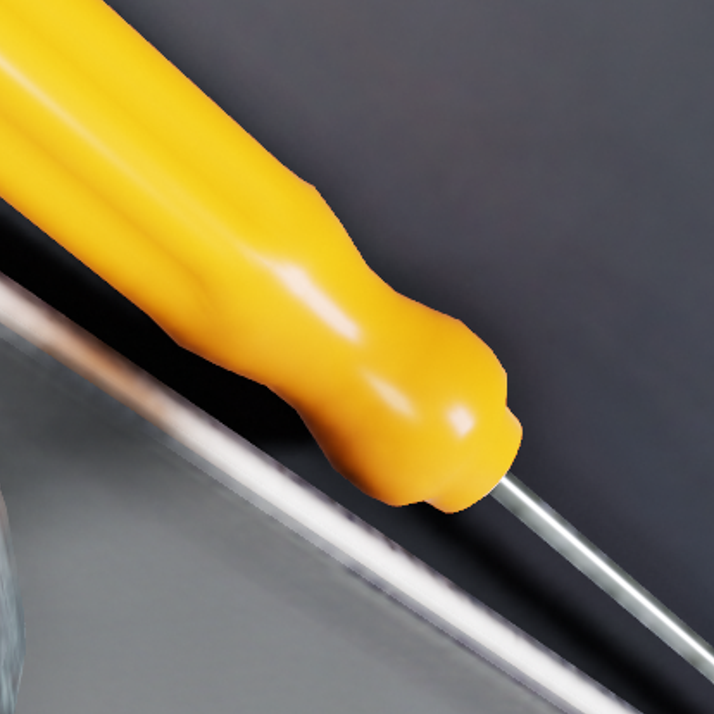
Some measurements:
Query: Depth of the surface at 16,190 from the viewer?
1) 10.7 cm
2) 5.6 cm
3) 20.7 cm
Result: 1) 10.7 cm
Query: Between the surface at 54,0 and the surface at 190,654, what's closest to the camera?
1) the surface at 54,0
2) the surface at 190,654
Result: 1) the surface at 54,0
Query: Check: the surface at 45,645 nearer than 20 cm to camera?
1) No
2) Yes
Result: 2) Yes
